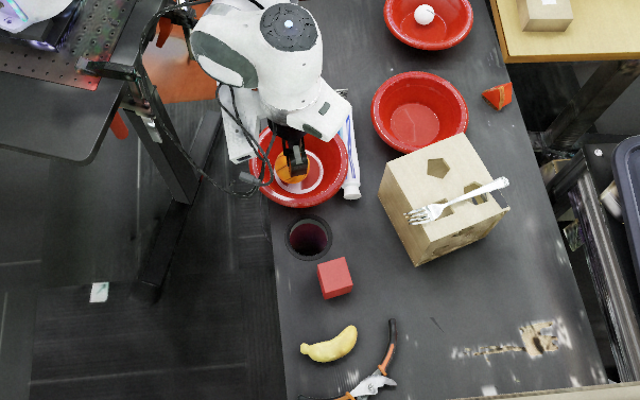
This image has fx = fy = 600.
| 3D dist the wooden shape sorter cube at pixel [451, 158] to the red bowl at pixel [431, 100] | 22 cm |
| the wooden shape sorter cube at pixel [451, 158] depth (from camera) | 97 cm |
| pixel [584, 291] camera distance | 180 cm |
